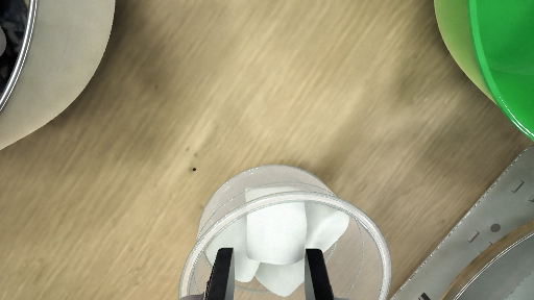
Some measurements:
Compute the distance along the gripper's forward axis from the finger tips to pixel 186,5. Reply in plain English.
I'd say 4.8 centimetres.
if the hand moves 3 centimetres straight ahead, does it still fall short of pixel 326,172
Reply YES or NO.
YES
Does pixel 326,172 lie left or right of the jaws? Reply in plain English.
Right, as far as I can tell.
What is the forward (approach-axis) distance from the jaw tips to pixel 393,293? Reply in plain English.
6.3 centimetres.
